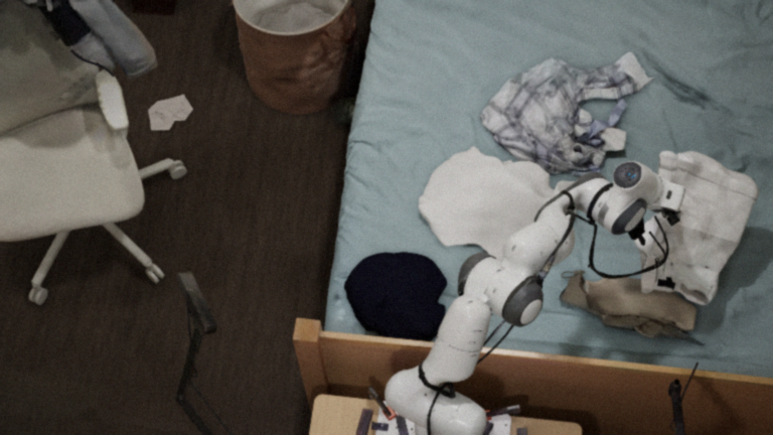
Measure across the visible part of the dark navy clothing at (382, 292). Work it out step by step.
Real size ≈ 25.5 cm
Opposite edges: (345, 289), (438, 298)
Size in pixels = √((438 - 345)² + (298 - 289)²) = 93 px
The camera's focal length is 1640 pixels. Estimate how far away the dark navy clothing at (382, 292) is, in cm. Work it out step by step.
Depth = focal length × real size / size in pixels = 1640 × 25.5 / 93 = 449.7 cm
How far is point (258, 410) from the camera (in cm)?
516.5
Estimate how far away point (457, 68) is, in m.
4.746
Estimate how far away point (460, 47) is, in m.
4.785
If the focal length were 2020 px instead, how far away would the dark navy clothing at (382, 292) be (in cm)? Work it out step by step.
Depth = focal length × real size / size in pixels = 2020 × 25.5 / 93 = 553.9 cm
